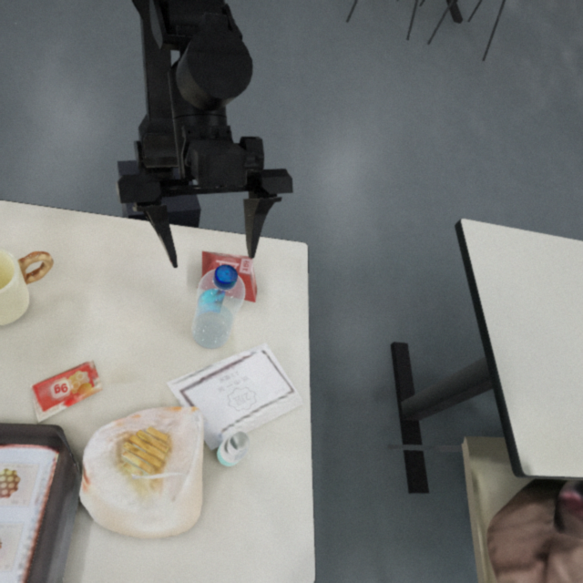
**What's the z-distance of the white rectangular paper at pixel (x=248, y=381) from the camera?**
approximately 72.0 centimetres

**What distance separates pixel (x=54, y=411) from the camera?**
approximately 62.0 centimetres

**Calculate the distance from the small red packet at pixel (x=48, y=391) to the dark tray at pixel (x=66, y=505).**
approximately 16.1 centimetres

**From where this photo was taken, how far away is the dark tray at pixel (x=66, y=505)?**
approximately 56.0 centimetres

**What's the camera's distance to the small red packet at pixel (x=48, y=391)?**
approximately 62.7 centimetres

